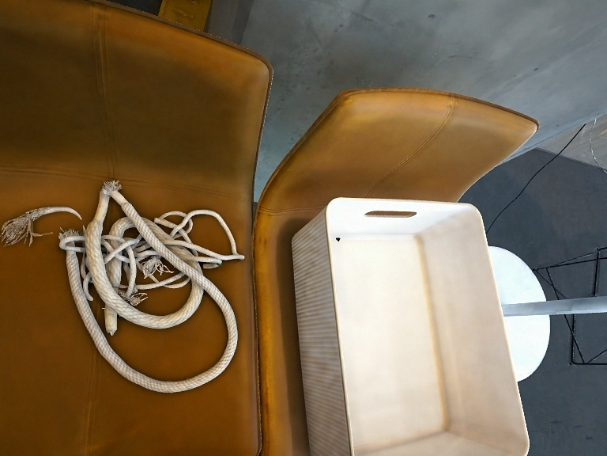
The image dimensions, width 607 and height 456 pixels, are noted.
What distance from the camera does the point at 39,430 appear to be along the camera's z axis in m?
0.486

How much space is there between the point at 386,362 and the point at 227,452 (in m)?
0.295

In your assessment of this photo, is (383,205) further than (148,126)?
Yes

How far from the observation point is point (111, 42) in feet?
1.232

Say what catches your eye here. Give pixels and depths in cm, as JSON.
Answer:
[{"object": "frayed white cord", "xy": [17, 226], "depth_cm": 52.1}, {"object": "thick white rope", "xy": [103, 283], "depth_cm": 51.7}, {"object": "long white cord", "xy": [217, 262], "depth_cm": 57.3}, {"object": "white storage box", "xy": [398, 297], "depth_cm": 71.4}, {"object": "braided white rope", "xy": [76, 290], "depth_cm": 53.2}]

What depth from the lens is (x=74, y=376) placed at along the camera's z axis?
0.517 meters

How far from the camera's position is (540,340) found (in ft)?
5.746

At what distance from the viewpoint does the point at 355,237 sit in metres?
0.707

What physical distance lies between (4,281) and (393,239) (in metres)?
0.619

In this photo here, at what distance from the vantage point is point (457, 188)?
2.315 ft

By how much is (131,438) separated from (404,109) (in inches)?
22.29

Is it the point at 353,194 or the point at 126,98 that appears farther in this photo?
the point at 353,194

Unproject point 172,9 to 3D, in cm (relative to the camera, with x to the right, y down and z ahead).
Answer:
(-40.3, -67.1, 118.1)

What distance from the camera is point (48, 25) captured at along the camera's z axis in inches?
13.92

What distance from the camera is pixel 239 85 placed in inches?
16.68

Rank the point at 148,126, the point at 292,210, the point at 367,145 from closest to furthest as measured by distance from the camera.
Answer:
the point at 148,126 → the point at 367,145 → the point at 292,210

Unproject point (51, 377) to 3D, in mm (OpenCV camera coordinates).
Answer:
(-333, 197, 507)

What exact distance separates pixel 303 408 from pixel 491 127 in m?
0.505
